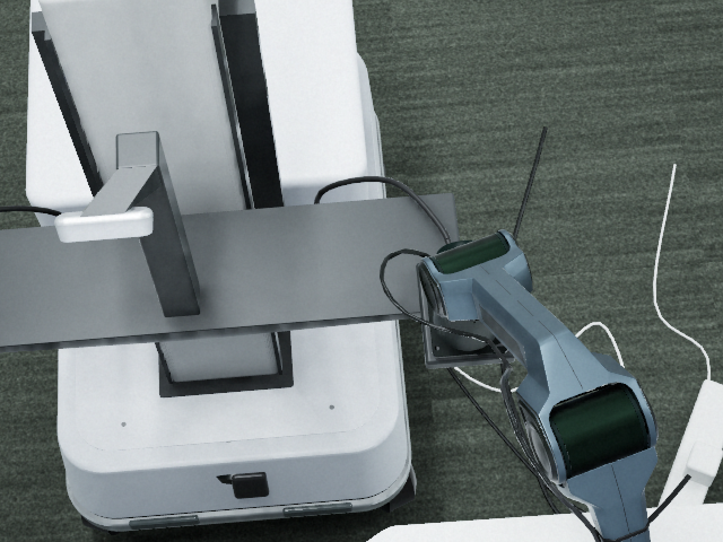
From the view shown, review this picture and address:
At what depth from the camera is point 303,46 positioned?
207.4 centimetres

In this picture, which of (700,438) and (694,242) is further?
(694,242)

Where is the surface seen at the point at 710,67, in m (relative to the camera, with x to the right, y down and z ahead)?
(0.647, -0.379, 2.904)

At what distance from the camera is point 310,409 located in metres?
2.180

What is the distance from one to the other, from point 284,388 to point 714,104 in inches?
43.90

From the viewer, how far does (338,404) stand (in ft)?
7.160

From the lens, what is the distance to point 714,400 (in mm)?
2567

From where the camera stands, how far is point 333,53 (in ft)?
6.784

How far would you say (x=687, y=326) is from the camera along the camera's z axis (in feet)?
8.735

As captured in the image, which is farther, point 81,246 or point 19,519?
point 19,519

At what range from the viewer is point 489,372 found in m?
2.634

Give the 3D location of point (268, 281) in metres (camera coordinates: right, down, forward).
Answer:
(-0.102, 0.012, 1.711)

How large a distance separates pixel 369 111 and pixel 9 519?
88.8 cm

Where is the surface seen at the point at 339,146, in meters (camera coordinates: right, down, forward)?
(-0.028, -0.160, 2.001)

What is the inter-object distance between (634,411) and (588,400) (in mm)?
39

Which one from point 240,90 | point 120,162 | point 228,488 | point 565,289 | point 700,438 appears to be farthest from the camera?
point 565,289

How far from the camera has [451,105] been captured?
288.2 centimetres

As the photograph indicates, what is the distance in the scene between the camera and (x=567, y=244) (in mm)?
2742

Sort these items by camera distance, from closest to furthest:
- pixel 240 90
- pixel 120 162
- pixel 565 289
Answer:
pixel 120 162 < pixel 240 90 < pixel 565 289

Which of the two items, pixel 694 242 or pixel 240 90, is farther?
pixel 694 242

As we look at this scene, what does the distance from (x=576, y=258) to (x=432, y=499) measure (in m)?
0.512

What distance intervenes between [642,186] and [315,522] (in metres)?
0.845

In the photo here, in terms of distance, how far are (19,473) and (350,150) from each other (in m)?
0.937
